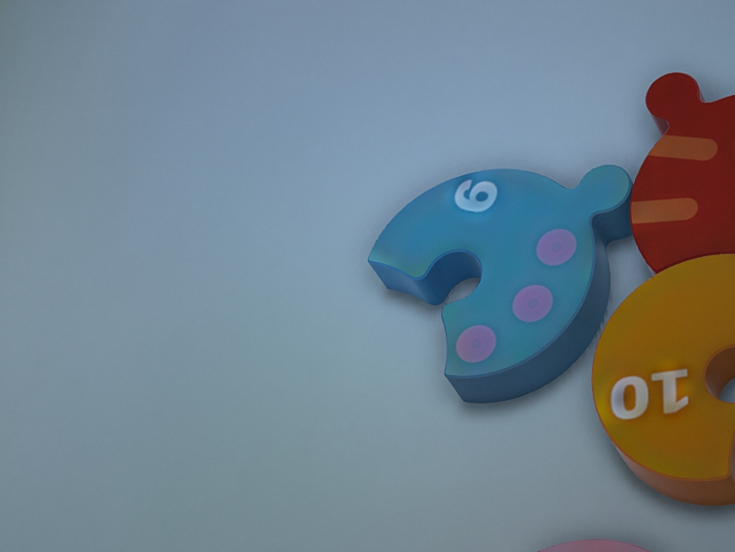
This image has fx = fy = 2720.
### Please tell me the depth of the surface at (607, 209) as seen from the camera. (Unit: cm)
approximately 56.5 cm

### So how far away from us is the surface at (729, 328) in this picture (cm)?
approximately 54.1 cm

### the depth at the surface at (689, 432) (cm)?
approximately 53.2 cm

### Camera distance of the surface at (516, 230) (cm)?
approximately 57.0 cm

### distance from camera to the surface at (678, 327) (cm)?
approximately 54.5 cm

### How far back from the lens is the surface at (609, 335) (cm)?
approximately 55.0 cm

